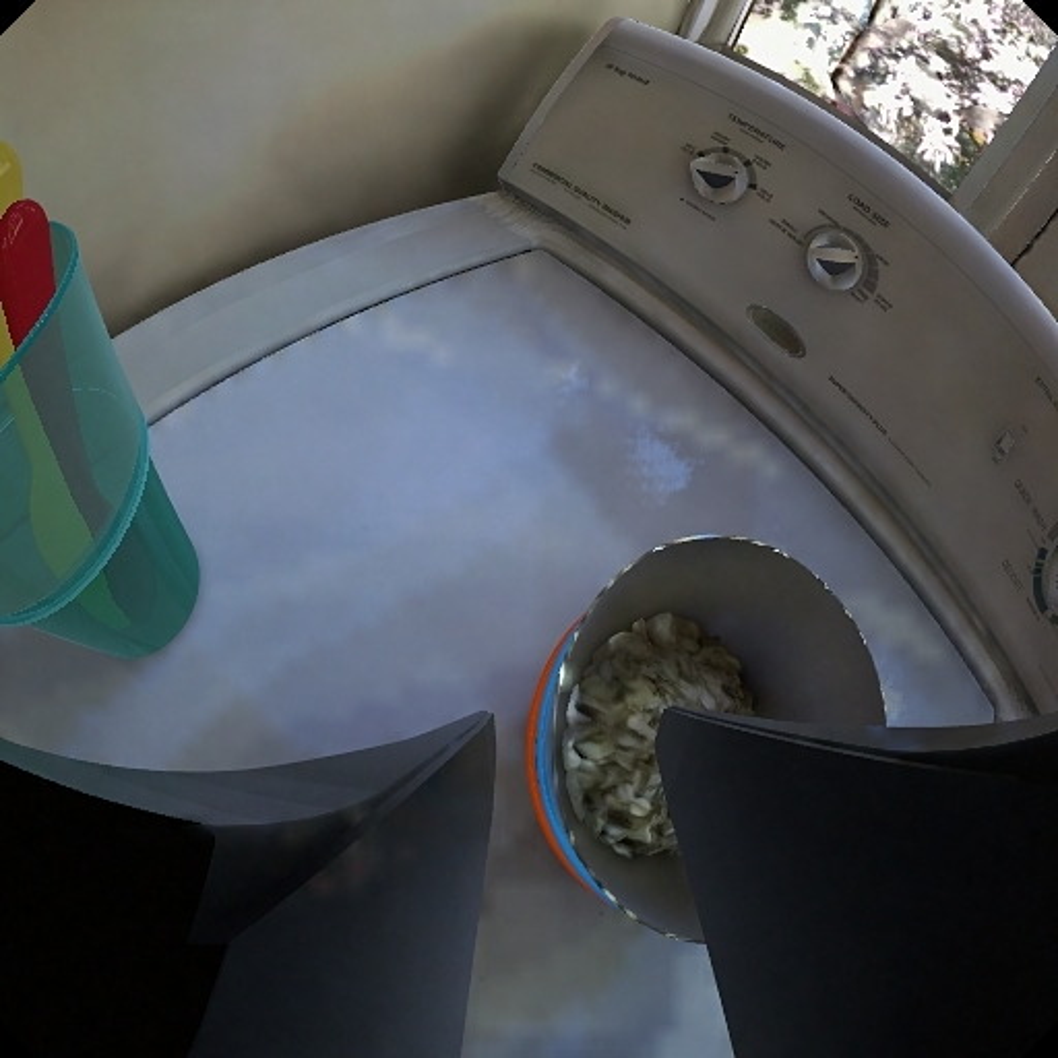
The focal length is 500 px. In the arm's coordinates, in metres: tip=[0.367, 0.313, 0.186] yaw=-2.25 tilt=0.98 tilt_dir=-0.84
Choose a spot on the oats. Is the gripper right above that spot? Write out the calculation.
Oats: pixel (608, 676)
Spot straight below the gripper: (491, 750)
Offset right in the image ≈ 0.034 m
Offset up in the image ≈ 0.023 m
Image right, in the arm's axes = (cos(yaw), sin(yaw)) = (cos(-2.25), sin(-2.25)) = (-0.628, -0.778)
Image up, in the arm's axes = (-sin(yaw), cos(yaw)) = (0.778, -0.628)
Move = offset right · image right + offset up · image up = 0.034 · (-0.628, -0.778) + 0.023 · (0.778, -0.628) = (-0.003, -0.041) m
New position = tip + move = (0.367, 0.313) + (-0.003, -0.041) = (0.364, 0.272) m
Distance to move = √((-0.003)² + (-0.041)²) = 0.041 m
Lined up (within 0.02 m)? 0.041 ≥ 0.02, so no
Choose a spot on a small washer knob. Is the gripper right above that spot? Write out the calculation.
Small washer knob: pixel (720, 187)
Spot straight below the gripper: (491, 750)
Offset right in the image ≈ 0.120 m
Offset up in the image ≈ 0.314 m
Image right, in the arm's axes = (cos(yaw), sin(yaw)) = (cos(-2.25), sin(-2.25)) = (-0.628, -0.778)
Image up, in the arm's axes = (-sin(yaw), cos(yaw)) = (0.778, -0.628)
Move = offset right · image right + offset up · image up = 0.120 · (-0.628, -0.778) + 0.314 · (0.778, -0.628) = (0.169, -0.291) m
New position = tip + move = (0.367, 0.313) + (0.169, -0.291) = (0.536, 0.022) m
Distance to move = √(0.169² + (-0.291)²) = 0.337 m
Lined up (within 0.02 m)? 0.337 ≥ 0.02, so no
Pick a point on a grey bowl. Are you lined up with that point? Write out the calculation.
Grey bowl: pixel (775, 641)
Spot straight below the gripper: (491, 750)
Offset right in the image ≈ 0.100 m
Offset up in the image ≈ 0.035 m
Image right, in the arm's axes = (cos(yaw), sin(yaw)) = (cos(-2.25), sin(-2.25)) = (-0.628, -0.778)
Image up, in the arm's axes = (-sin(yaw), cos(yaw)) = (0.778, -0.628)
Move = offset right · image right + offset up · image up = 0.100 · (-0.628, -0.778) + 0.035 · (0.778, -0.628) = (-0.036, -0.100) m
New position = tip + move = (0.367, 0.313) + (-0.036, -0.100) = (0.331, 0.213) m
Distance to move = √((-0.036)² + (-0.100)²) = 0.106 m
Lined up (within 0.02 m)? 0.106 ≥ 0.02, so no
